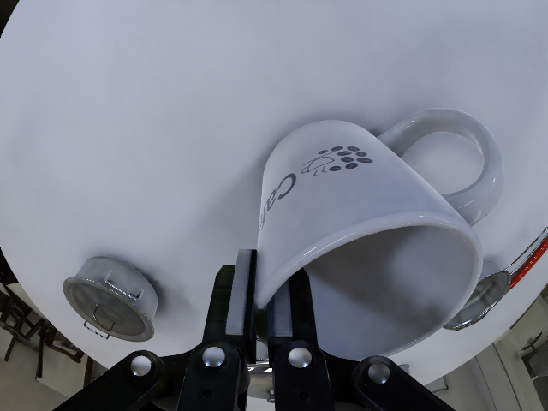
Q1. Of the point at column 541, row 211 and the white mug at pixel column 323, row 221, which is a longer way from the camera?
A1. I'd go with the point at column 541, row 211.

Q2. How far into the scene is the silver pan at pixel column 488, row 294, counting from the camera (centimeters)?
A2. The camera is 23 cm from the silver pan at pixel column 488, row 294.

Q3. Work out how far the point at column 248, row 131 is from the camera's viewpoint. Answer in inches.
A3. About 6 in.

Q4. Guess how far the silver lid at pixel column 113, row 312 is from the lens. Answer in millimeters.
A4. Its depth is about 186 mm.

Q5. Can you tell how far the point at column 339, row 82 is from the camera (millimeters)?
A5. About 129 mm from the camera.

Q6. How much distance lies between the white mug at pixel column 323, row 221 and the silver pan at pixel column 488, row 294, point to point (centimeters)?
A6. That's roughly 32 cm.

